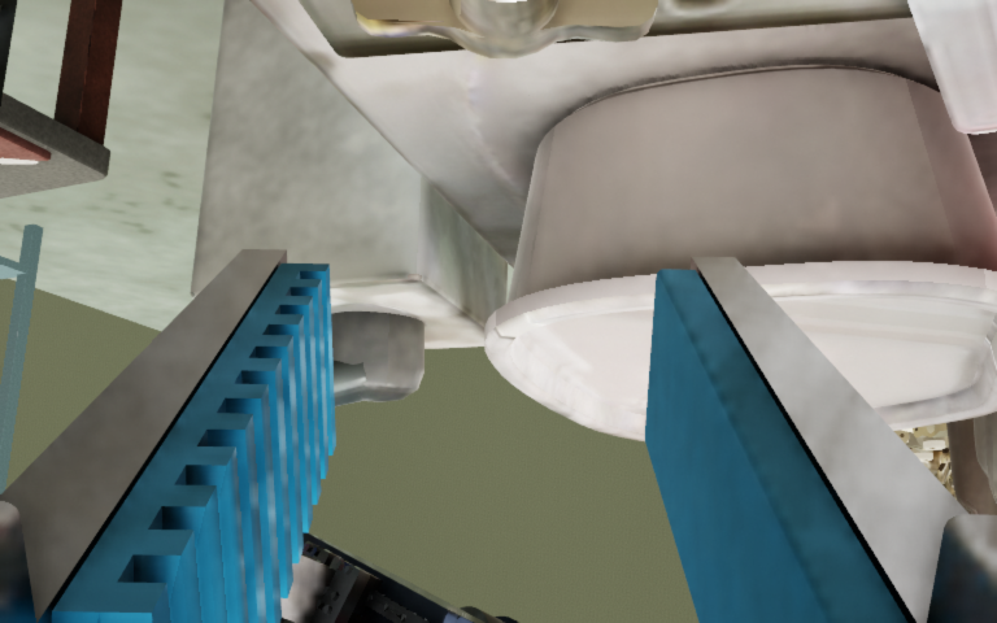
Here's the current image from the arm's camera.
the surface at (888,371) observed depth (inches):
12.9
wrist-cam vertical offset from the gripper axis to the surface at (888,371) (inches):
3.7 down
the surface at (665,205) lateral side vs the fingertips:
right
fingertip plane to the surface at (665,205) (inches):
5.7
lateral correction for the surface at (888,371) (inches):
4.9 to the right
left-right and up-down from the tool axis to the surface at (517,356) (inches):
0.3 to the right, 2.9 down
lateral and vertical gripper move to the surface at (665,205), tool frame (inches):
1.5 to the right, 0.9 down
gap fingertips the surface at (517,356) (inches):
7.9
